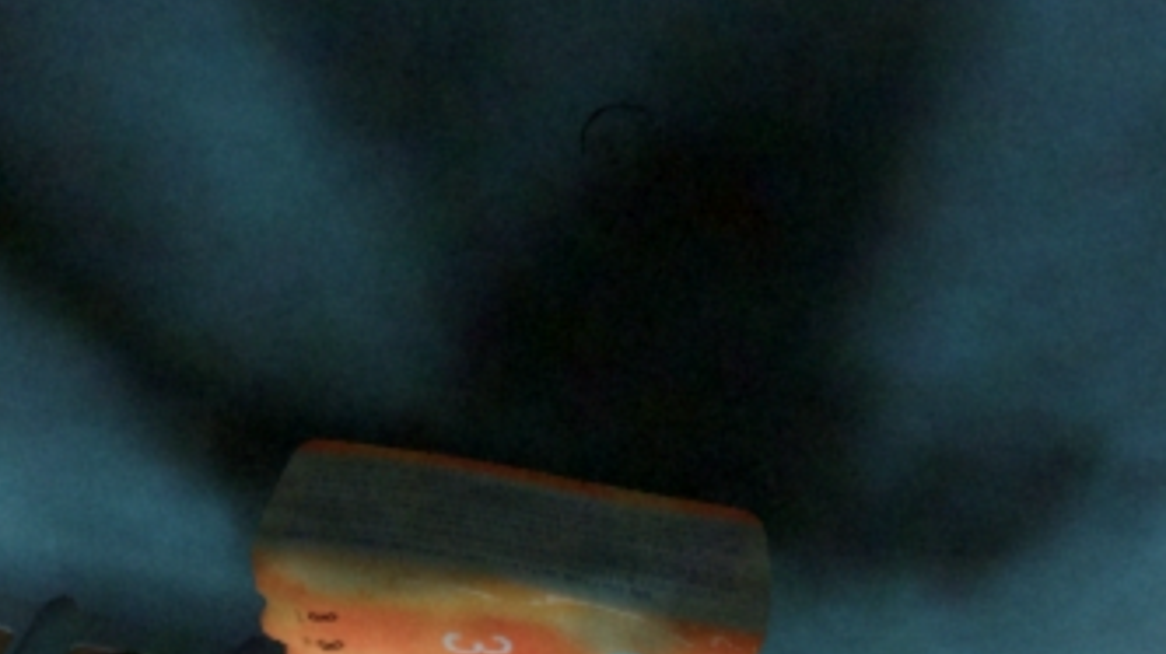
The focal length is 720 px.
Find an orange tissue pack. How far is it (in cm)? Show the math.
Pixel: (646, 634)
Endpoints: (252, 562), (766, 636)
Span in the image = √((766 - 252)² + (636 - 562)²) = 519 px
Real span ≈ 6.8 cm
Depth = focal length × real span / span in the image = 720 × 6.8 / 519 = 9.4 cm
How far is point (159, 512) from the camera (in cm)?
13.5
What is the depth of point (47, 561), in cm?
13.8
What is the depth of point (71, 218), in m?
0.083
